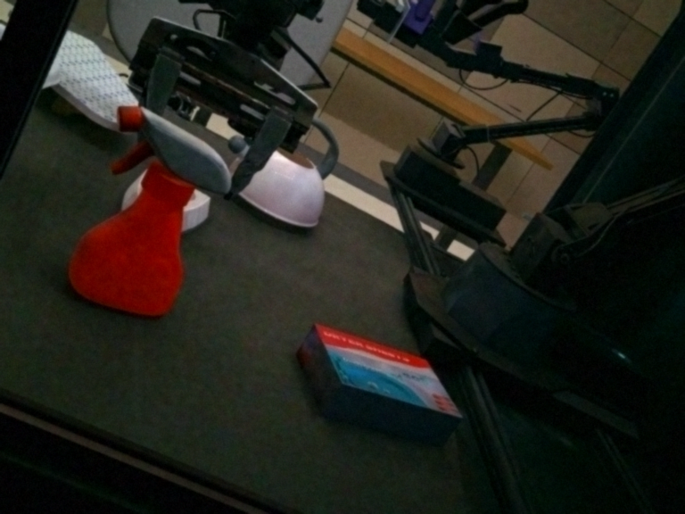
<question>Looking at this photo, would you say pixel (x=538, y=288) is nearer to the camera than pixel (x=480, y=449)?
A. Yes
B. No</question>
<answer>B.</answer>
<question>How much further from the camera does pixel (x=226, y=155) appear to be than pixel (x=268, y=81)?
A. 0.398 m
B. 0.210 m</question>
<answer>A.</answer>
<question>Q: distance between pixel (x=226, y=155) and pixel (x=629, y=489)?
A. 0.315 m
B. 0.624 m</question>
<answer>B.</answer>
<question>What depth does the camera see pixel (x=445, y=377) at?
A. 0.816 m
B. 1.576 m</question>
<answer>A.</answer>
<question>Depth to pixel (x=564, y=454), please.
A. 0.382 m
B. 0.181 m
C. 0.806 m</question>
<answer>C.</answer>
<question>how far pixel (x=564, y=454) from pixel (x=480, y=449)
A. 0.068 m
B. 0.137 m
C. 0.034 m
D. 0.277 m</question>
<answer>B.</answer>
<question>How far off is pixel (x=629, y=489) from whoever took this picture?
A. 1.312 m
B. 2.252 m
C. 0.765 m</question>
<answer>C.</answer>
